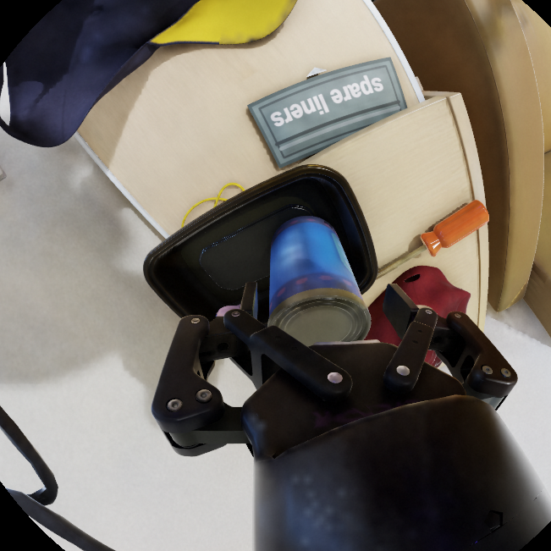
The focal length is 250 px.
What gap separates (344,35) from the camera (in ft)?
0.487

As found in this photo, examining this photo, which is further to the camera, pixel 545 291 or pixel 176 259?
pixel 545 291

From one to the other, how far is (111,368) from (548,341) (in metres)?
0.845

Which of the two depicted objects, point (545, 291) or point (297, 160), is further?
point (545, 291)

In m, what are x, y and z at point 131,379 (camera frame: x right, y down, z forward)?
(-0.192, 0.136, 0.268)

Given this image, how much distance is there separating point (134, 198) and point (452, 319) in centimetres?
33.1

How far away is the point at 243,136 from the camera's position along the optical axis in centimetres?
22.2

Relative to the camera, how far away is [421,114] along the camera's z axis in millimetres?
166

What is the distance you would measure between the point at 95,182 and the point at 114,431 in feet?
1.242

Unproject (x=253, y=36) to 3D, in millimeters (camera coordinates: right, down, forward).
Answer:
(-25, -216, 149)

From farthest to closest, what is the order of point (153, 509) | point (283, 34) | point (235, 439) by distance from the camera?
point (153, 509) > point (283, 34) > point (235, 439)

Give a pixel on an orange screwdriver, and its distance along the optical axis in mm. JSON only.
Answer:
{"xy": [461, 220], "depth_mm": 206}

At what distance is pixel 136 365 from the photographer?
0.287 metres

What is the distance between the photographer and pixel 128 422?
0.754ft

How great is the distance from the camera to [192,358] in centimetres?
8.5

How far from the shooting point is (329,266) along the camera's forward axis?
0.560ft

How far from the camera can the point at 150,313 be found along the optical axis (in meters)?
0.350

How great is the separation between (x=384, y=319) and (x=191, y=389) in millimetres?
267
